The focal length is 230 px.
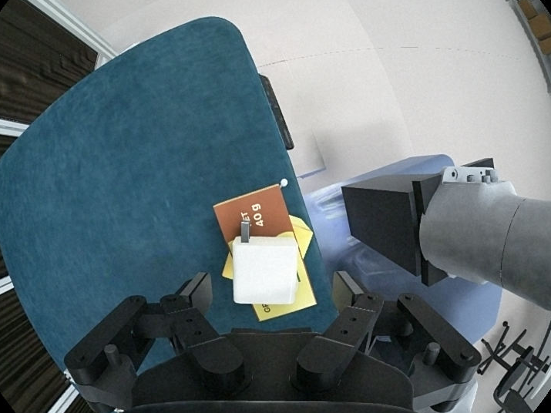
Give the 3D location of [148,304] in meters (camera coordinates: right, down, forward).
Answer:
(-0.064, 0.050, 0.097)

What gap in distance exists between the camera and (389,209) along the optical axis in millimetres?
366

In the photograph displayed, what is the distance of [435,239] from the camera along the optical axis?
259 millimetres

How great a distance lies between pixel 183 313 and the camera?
7.8 centimetres

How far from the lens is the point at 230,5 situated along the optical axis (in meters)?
0.834

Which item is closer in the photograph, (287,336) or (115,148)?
(287,336)

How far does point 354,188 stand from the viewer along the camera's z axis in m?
0.509

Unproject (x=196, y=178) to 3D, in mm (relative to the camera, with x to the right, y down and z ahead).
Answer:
(-99, -35, 275)

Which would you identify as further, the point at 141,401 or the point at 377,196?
the point at 377,196

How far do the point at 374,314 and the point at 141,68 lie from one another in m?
0.377

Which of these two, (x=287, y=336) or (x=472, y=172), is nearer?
(x=287, y=336)

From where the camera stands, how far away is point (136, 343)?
0.271ft

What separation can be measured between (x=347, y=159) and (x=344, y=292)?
3.007ft

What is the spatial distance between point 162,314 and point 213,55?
0.306 m

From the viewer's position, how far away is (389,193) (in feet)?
1.158

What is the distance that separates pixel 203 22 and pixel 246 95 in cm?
14.6

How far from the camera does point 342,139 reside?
94.4 cm
